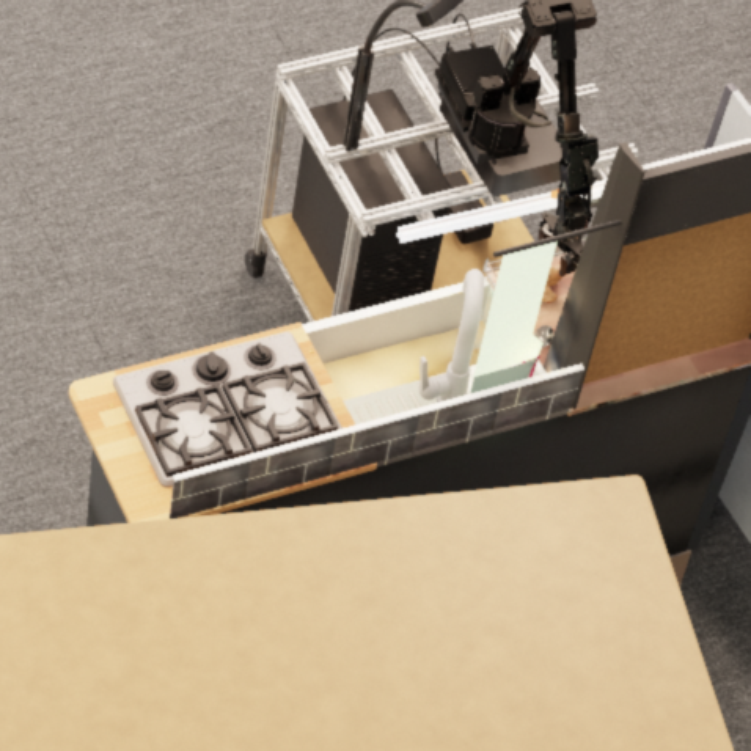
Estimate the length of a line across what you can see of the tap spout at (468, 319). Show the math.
True span ≈ 16.7 cm
Edge pixels: (460, 375), (476, 268)
Span in the image = √((476 − 460)² + (375 − 268)²) = 108 px
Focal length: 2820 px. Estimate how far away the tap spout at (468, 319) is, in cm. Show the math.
Depth = focal length × true span / span in the image = 2820 × 16.7 / 108 = 436.1 cm
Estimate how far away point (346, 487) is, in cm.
417.3
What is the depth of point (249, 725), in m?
3.621
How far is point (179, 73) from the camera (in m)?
5.346
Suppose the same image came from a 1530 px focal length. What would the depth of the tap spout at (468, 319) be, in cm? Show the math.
Depth = focal length × true span / span in the image = 1530 × 16.7 / 108 = 236.6 cm
